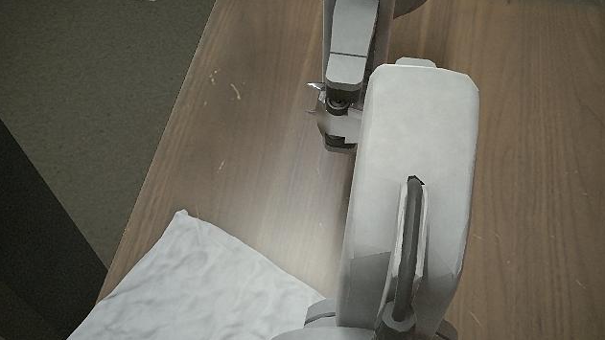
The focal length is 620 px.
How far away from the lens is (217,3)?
647 millimetres

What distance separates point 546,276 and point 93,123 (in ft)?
4.604

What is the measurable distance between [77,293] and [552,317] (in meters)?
0.746

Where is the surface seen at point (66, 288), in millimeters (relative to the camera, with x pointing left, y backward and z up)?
(355, -933, -179)

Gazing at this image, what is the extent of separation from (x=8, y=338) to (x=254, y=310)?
75.0cm

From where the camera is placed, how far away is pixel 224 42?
2.026ft

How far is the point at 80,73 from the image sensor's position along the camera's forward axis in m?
1.745

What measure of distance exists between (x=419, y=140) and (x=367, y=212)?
2.8 centimetres

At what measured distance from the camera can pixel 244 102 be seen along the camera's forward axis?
57.7cm

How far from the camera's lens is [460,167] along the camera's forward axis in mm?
181

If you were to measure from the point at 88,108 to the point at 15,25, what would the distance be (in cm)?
42.1

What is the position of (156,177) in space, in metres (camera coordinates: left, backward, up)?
(0.126, -0.534, -0.007)

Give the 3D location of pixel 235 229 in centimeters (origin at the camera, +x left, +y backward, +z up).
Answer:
(5.5, -50.6, -4.9)

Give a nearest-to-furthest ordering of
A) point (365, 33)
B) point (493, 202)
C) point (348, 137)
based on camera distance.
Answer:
point (365, 33)
point (348, 137)
point (493, 202)

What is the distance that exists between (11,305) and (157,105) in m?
0.907

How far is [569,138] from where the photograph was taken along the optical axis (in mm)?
550

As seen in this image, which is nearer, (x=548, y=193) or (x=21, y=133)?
(x=548, y=193)

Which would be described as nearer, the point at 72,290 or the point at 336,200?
the point at 336,200

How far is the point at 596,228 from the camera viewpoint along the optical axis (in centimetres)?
50.2

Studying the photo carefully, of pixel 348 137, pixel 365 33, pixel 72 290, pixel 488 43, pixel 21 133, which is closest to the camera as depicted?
pixel 365 33

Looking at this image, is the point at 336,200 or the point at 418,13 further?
the point at 418,13

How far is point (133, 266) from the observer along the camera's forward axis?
0.490 metres

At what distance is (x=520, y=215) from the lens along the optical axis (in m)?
0.509
